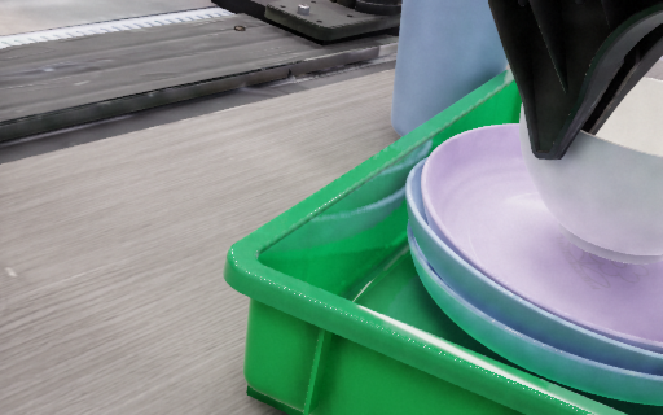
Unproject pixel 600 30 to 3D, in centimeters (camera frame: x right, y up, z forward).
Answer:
(10.9, 7.2, 46.2)

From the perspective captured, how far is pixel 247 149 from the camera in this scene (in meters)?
0.702

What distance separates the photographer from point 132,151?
669mm

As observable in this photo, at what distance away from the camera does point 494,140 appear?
2.042ft

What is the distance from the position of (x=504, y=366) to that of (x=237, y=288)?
0.104m

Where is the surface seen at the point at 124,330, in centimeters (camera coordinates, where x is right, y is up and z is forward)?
(-9.0, -5.3, 49.6)

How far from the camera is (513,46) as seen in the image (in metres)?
0.492

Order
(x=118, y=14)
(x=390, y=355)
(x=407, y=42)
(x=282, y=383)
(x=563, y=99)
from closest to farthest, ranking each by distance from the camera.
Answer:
(x=390, y=355)
(x=282, y=383)
(x=563, y=99)
(x=407, y=42)
(x=118, y=14)

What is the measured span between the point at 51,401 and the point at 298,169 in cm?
28.1

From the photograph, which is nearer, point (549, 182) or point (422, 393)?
point (422, 393)

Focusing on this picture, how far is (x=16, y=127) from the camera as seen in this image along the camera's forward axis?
675 mm

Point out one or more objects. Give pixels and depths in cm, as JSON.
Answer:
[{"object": "blue plate", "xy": [497, 339], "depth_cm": 49.4}]

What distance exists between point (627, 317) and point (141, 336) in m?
0.223

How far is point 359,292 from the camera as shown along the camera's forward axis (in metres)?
0.553

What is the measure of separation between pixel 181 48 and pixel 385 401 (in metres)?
0.474

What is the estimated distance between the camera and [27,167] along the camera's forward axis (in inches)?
24.53

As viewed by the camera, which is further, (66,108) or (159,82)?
(159,82)

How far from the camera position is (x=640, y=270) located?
57.0 cm
